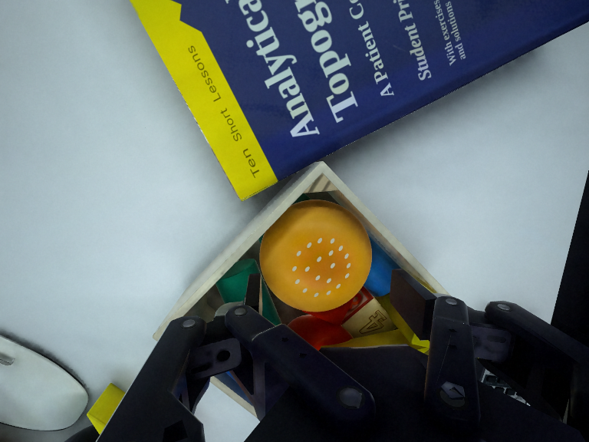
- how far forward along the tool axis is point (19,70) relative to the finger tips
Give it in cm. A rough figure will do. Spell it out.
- Five centimetres
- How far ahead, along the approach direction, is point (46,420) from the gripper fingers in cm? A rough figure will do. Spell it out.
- Three centimetres
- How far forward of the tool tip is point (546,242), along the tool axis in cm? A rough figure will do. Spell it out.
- Five centimetres
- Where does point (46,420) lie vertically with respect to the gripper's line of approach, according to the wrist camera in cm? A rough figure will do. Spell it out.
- Down twelve centimetres
